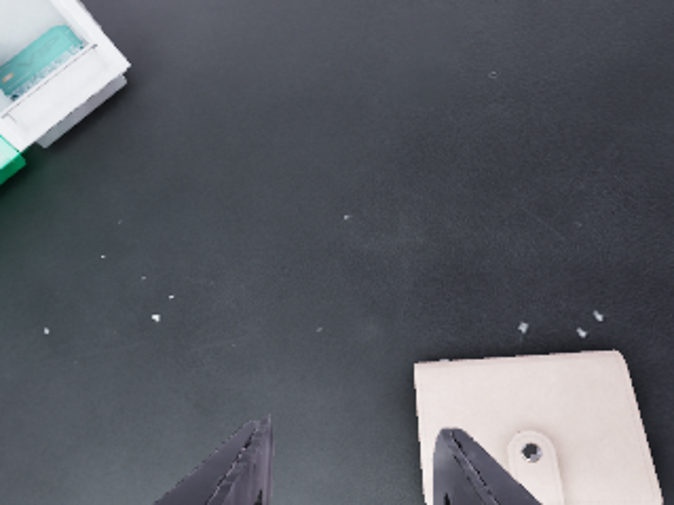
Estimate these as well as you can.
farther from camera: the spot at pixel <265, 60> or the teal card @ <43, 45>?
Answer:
teal card @ <43, 45>
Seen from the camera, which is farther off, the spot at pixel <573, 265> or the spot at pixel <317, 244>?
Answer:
spot at pixel <317, 244>
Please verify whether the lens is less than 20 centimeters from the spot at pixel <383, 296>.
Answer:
No
